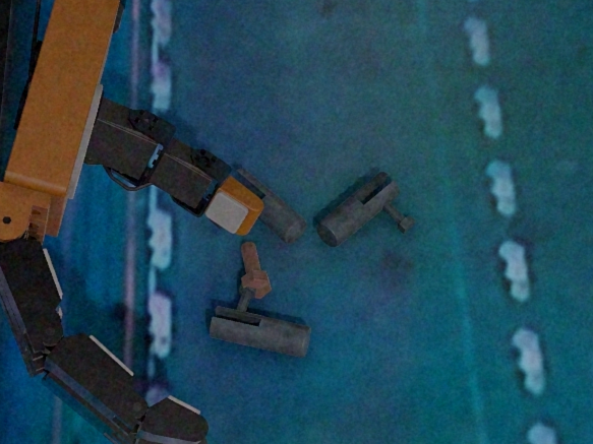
### Can you estimate how far the pinkish-brown bolt seen at x=251, y=265 is from the slotted grey cylinder seen at x=341, y=230? Answer in cm.
Approximately 7 cm.

### Let me know the depth of the pinkish-brown bolt seen at x=251, y=265. Answer in cm.
It's about 114 cm away.

### Camera-to-spot at x=372, y=96 range? Answer in cm.
Estimated at 126 cm.

### The spot at x=370, y=76 is how far from the camera? Answer in cm.
Close to 127 cm.

### In terms of distance from the camera, does the spot at x=476, y=17 exceed the spot at x=426, y=424?
yes

### Give me the direct distance from the spot at x=426, y=424 to the spot at x=372, y=96. Answer in cm.
Straight line: 30 cm.

### Find the distance between the spot at x=378, y=154 and the camera. Answer in cm.
The depth is 122 cm.

### Range to the spot at x=579, y=394? Answer in cm.
About 109 cm from the camera.

